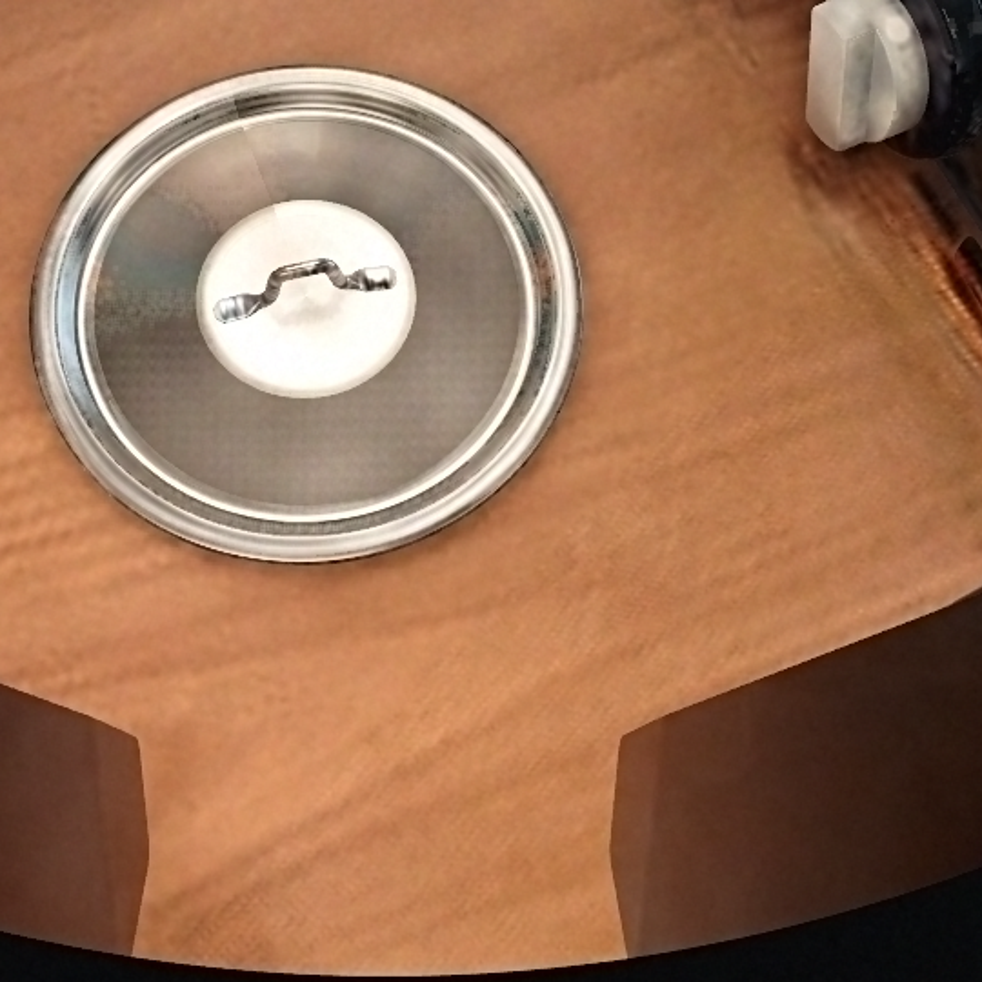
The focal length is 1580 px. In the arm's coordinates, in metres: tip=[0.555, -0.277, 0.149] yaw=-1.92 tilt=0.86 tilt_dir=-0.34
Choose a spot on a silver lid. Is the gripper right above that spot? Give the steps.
Silver lid: at (217, 350)
Where the gripper would land: (387, 937)
Gap right in the image ~ -0.032 m
Gap up in the image ~ 0.101 m
Image right, in the arm's axes = (cos(yaw), sin(yaw)) = (cos(-1.92), sin(-1.92)) = (-0.342, -0.940)
Image up, in the arm's axes = (-sin(yaw), cos(yaw)) = (0.940, -0.342)
Move = gap right * image right + gap up * image up = -0.032 * (-0.342, -0.940) + 0.101 * (0.940, -0.342) = (0.106, -0.004) m
Target = tip + move = (0.555, -0.277) + (0.106, -0.004) = (0.661, -0.281) m
Distance to move = sqrt(0.106**2 + (-0.004)**2) = 0.106 m
Lined up (within 0.02 m)? 0.106 >= 0.02, so no
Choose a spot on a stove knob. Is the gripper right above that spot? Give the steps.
Stove knob: at (877, 99)
Where the gripper would land: (387, 937)
Gap right in the image ~ 0.087 m
Gap up in the image ~ 0.144 m
Image right, in the arm's axes = (cos(yaw), sin(yaw)) = (cos(-1.92), sin(-1.92)) = (-0.342, -0.940)
Image up, in the arm's axes = (-sin(yaw), cos(yaw)) = (0.940, -0.342)
Move = gap right * image right + gap up * image up = 0.087 * (-0.342, -0.940) + 0.144 * (0.940, -0.342) = (0.106, -0.131) m
Target = tip + move = (0.555, -0.277) + (0.106, -0.131) = (0.661, -0.408) m
Distance to move = sqrt(0.106**2 + (-0.131)**2) = 0.169 m
Lined up (within 0.02 m)? 0.169 >= 0.02, so no
